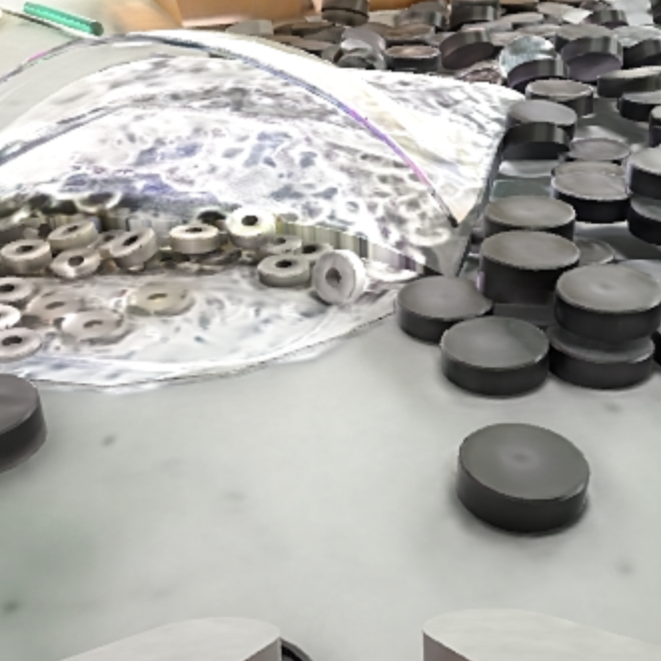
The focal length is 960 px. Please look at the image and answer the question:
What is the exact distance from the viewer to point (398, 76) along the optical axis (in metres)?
0.49

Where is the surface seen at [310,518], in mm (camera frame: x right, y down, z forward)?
(-5, 48, 244)

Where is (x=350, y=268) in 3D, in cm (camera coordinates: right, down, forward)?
(0.7, -2.1, 32.9)

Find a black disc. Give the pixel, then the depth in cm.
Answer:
(514,466), 24.3 cm

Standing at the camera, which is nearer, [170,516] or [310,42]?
[170,516]

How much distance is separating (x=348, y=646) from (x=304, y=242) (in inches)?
7.89

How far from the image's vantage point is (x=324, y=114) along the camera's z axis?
1.404 feet

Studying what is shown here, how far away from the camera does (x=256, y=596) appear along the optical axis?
222mm

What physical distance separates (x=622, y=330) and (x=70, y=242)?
0.21 metres

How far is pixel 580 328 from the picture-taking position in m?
0.29

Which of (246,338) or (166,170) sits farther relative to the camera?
(166,170)

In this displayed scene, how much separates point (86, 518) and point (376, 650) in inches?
3.39

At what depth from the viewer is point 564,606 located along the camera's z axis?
8.45 inches

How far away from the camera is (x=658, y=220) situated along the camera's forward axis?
0.34 meters

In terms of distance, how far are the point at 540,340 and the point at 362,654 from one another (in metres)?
0.13

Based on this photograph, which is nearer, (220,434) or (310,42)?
(220,434)

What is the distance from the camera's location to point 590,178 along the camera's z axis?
15.05 inches

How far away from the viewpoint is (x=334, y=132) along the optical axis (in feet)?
1.36
